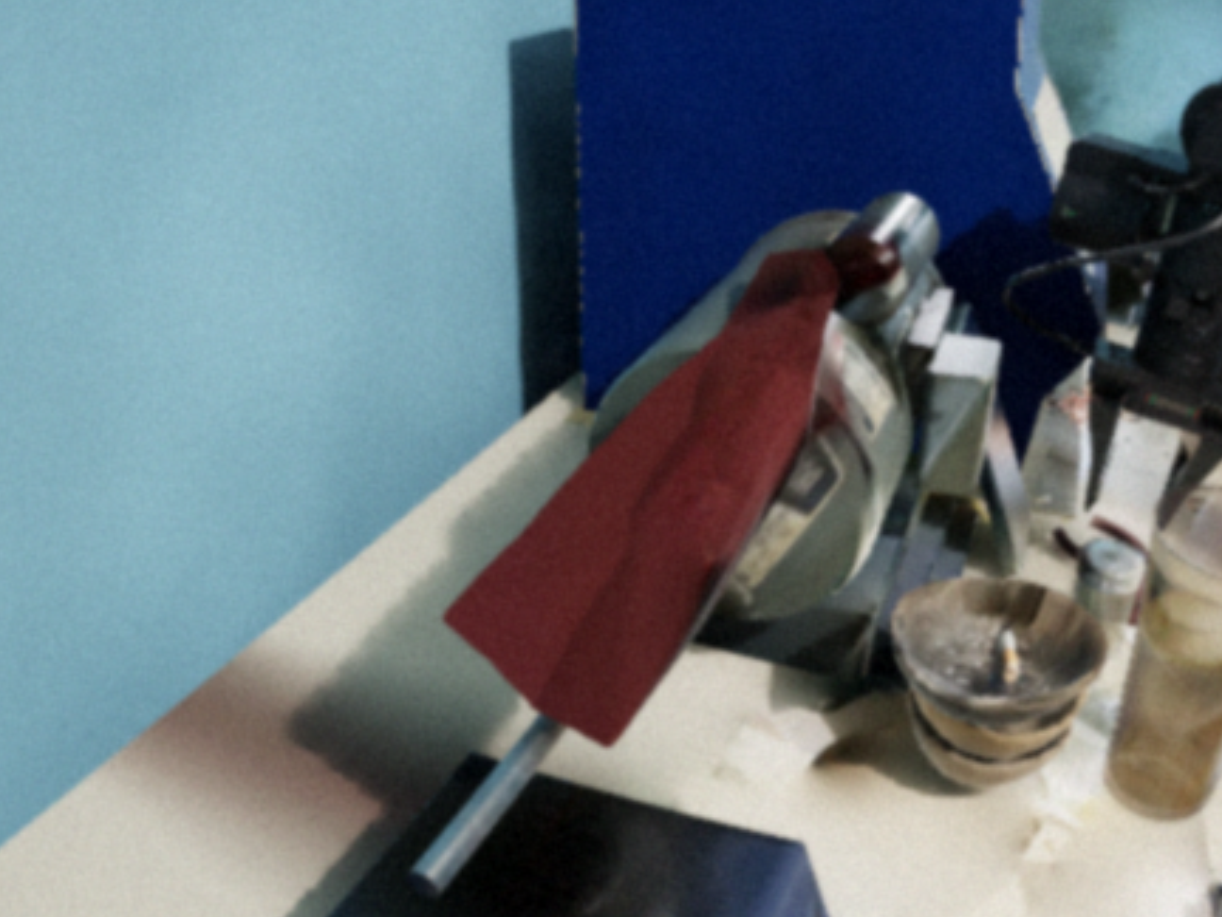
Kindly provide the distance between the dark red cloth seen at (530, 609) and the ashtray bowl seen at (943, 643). The distance is about 24.6 cm.
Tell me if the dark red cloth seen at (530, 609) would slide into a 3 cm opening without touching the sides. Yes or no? no
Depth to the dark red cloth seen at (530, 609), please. I'd say 39.4 cm.
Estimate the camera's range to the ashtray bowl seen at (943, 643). Roughly 51.4 cm from the viewpoint.
